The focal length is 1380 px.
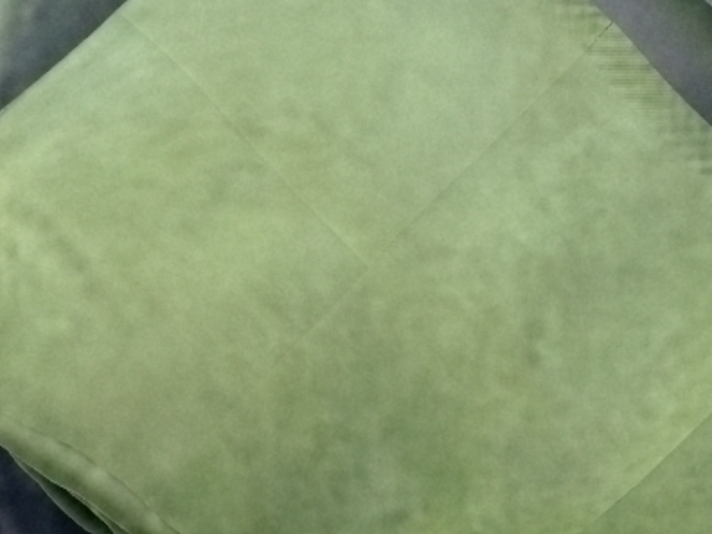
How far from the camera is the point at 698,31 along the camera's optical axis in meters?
0.175

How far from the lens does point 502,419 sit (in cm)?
13.5

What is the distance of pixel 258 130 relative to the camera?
0.129 m

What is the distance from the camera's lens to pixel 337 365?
0.430 ft

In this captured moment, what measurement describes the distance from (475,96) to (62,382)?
4.7 cm

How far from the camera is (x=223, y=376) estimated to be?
0.128 m

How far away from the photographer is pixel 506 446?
0.442 feet

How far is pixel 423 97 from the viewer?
13.3cm

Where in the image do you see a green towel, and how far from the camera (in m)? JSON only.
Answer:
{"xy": [383, 207], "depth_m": 0.132}

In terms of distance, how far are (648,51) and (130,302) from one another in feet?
0.283

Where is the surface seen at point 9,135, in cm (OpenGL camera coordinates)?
(-3.1, 1.2, -12.5)

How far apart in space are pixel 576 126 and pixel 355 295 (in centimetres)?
2.7

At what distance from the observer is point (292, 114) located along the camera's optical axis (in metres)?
0.131

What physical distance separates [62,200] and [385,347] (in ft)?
0.108

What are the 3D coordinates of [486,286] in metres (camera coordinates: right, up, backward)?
(0.013, -0.002, -0.135)
